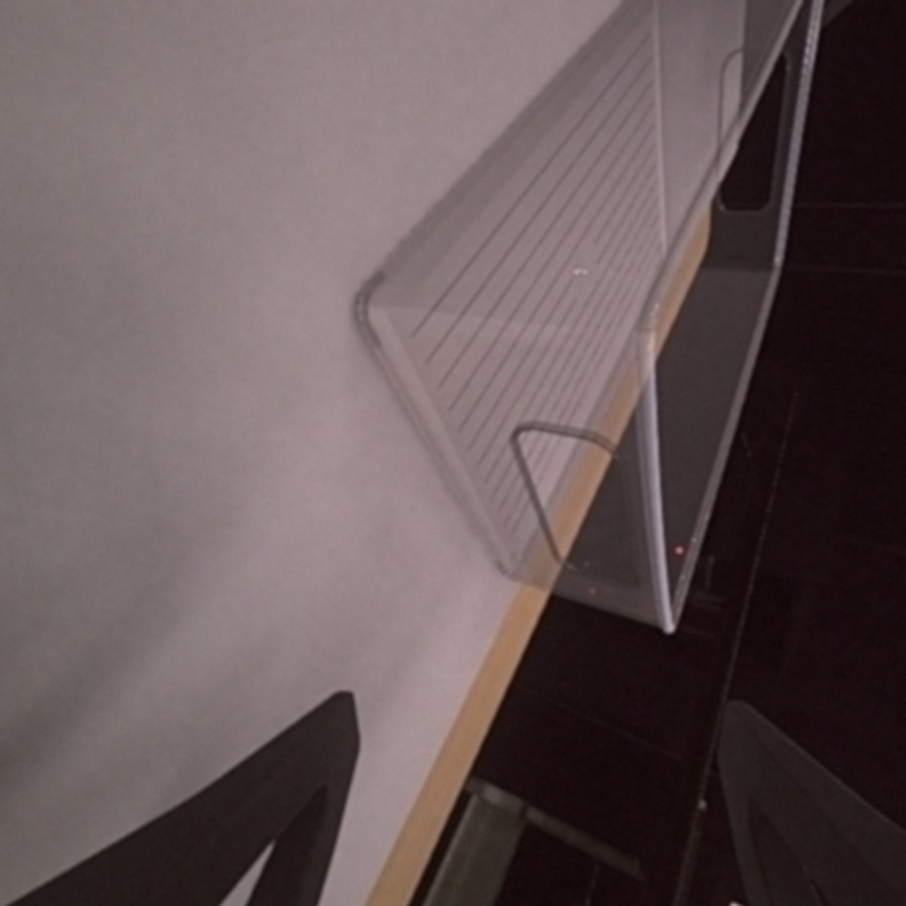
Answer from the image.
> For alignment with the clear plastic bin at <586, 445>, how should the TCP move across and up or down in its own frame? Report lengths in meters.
right by 0.021, down by 0.011
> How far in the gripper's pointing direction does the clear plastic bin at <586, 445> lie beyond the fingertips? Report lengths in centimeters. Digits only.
19.4
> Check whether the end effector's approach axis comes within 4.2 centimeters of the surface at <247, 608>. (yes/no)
No
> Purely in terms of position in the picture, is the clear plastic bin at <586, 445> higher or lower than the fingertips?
Higher
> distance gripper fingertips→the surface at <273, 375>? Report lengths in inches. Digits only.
3.6
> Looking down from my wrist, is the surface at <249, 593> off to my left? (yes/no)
Yes
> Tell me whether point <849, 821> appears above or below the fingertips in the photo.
Below
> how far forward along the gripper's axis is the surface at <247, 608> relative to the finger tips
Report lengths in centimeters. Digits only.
2.7
